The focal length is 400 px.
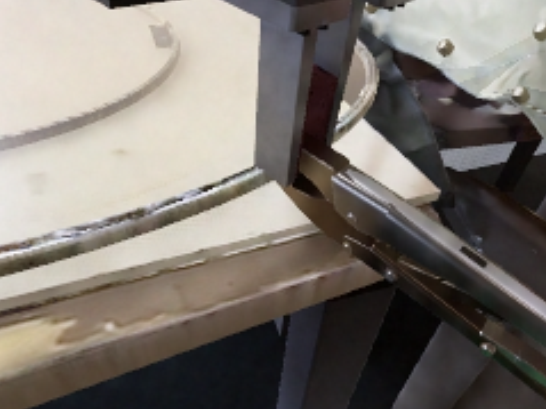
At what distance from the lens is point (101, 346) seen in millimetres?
162

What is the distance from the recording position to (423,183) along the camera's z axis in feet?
0.779

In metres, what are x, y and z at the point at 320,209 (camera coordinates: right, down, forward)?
(0.024, 0.002, 0.170)

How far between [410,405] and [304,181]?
22.70 inches

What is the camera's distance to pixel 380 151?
0.262 metres

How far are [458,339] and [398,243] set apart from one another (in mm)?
403

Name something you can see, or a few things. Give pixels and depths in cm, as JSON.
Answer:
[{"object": "locking pliers", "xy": [428, 259], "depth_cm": 13.6}]

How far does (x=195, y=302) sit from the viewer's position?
177 mm

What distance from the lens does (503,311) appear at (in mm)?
123

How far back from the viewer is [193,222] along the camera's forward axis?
204mm

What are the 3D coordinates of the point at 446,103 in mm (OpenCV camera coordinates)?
(210, -118, 438)

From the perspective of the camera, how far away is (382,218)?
141 mm

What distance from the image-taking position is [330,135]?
0.537 ft

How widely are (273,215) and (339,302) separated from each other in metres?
0.059
